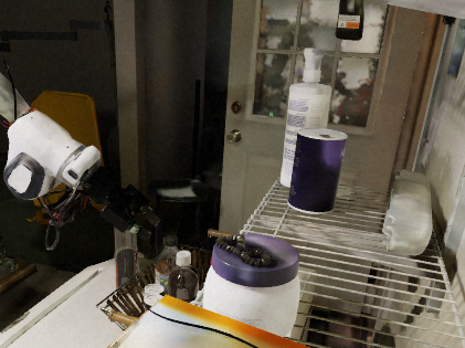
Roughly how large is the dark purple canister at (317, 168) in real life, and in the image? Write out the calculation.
Real size ≈ 15.8 cm
Opposite edges: (311, 214), (323, 128)
Size in the image = √((323 − 311)² + (214 − 128)²) = 87 px
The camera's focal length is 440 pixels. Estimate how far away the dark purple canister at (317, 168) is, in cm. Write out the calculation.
Depth = focal length × real size / size in the image = 440 × 15.8 / 87 = 79.9 cm
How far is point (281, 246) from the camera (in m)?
0.47
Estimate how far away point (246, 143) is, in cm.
223.2
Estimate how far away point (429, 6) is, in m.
0.59
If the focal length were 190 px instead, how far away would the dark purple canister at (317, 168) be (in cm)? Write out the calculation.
Depth = focal length × real size / size in the image = 190 × 15.8 / 87 = 34.5 cm
